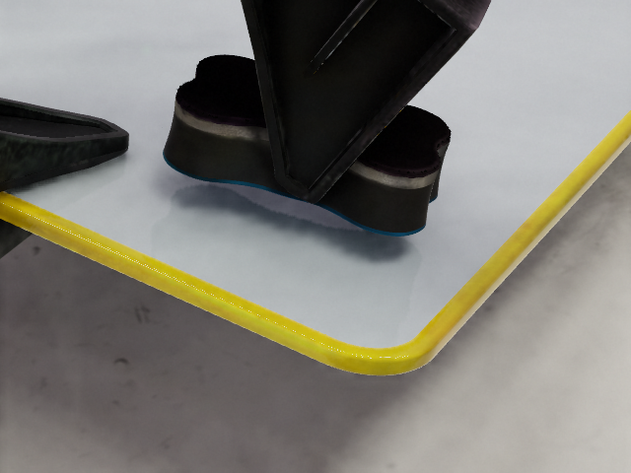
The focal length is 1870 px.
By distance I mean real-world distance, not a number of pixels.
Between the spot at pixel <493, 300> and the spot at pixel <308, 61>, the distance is 0.159 metres.
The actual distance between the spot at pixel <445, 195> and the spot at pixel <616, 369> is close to 0.093 metres.
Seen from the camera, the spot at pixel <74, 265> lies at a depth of 0.611 metres.
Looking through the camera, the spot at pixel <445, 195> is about 0.536 metres away.
